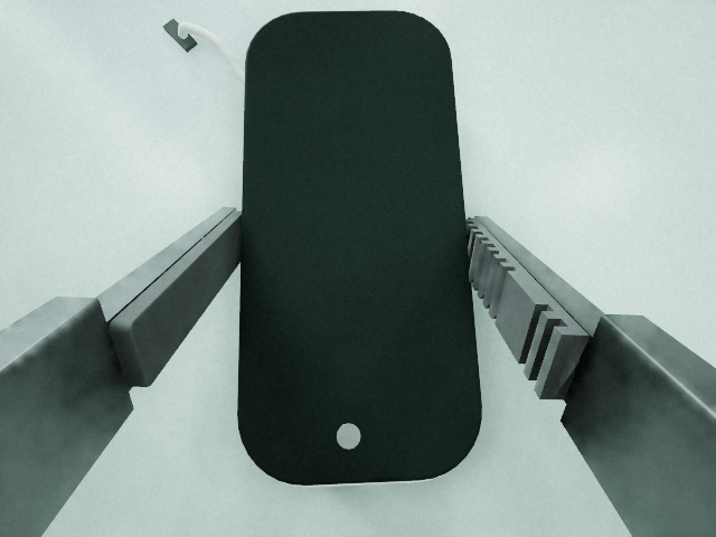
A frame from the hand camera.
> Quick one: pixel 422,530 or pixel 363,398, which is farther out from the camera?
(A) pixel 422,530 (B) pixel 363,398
A
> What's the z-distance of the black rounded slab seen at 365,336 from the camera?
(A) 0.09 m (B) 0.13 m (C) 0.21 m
A
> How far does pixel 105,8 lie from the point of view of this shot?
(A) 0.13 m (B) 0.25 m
A
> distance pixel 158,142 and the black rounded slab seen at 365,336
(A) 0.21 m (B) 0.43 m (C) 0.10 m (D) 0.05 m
C
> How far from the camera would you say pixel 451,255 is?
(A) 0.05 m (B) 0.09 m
B
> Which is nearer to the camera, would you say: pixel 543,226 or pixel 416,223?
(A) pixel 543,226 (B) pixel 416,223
B
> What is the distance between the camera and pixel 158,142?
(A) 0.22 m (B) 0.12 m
B
